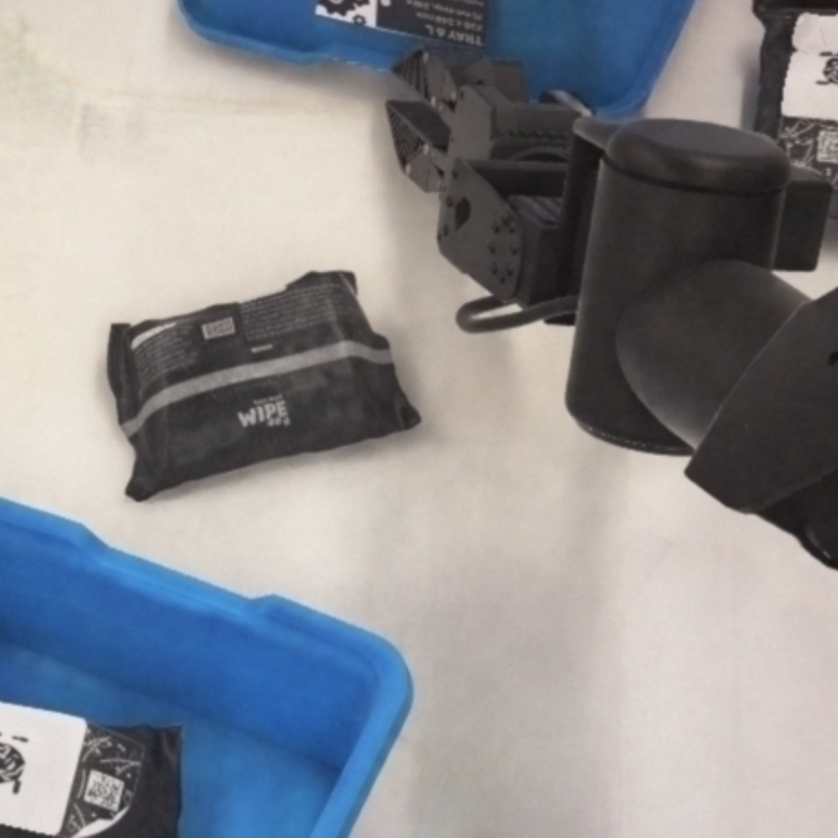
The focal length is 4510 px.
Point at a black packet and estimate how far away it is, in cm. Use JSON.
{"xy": [294, 345], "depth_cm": 203.6}
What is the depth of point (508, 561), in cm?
200.3
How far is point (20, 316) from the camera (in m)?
2.10
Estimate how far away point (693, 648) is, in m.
1.97
